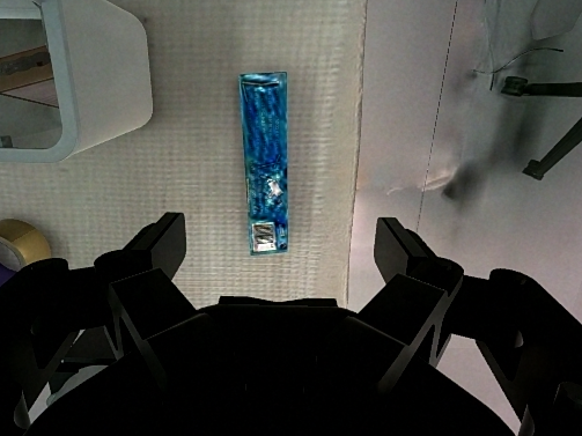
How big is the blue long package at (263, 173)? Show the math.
True size ≈ 21.0 cm
Edges: (263, 72), (264, 254)
Size in the image = √((264 - 263)² + (254 - 72)²) = 182 px
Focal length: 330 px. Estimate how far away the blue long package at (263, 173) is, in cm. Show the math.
Distance from the camera = focal length × true size / size in the image = 330 × 21.0 / 182 = 38.1 cm
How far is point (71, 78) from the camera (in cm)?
23.6
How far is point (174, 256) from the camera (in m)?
0.132
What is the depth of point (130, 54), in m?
0.331
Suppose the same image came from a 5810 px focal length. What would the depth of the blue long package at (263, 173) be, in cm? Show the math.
Distance from the camera = focal length × true size / size in the image = 5810 × 21.0 / 182 = 670.4 cm
